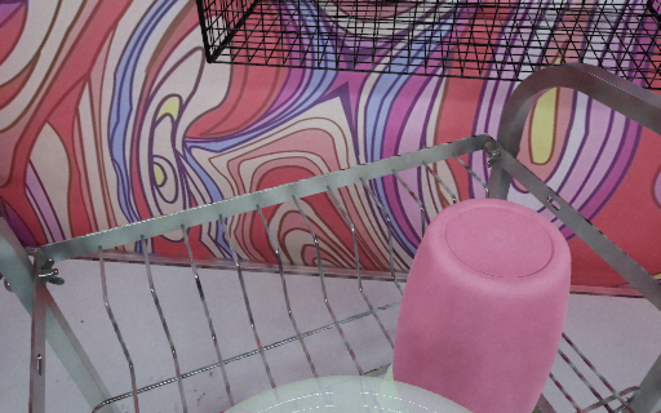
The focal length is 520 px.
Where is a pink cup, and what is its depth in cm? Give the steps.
Pixel: (470, 329)
Edges: (406, 282), (563, 327)
Apparent size = √((563 − 406)² + (327 − 282)²) = 163 px
Physical size ≈ 6.7 cm
Depth = focal length × physical size ÷ apparent size = 520 × 6.7 ÷ 163 = 21.4 cm
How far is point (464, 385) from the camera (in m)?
0.226
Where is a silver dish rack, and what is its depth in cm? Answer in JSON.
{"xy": [586, 81], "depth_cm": 27.5}
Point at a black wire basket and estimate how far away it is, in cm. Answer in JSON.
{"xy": [213, 54], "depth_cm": 37.2}
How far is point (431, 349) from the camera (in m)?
0.226
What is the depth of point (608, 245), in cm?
28.7
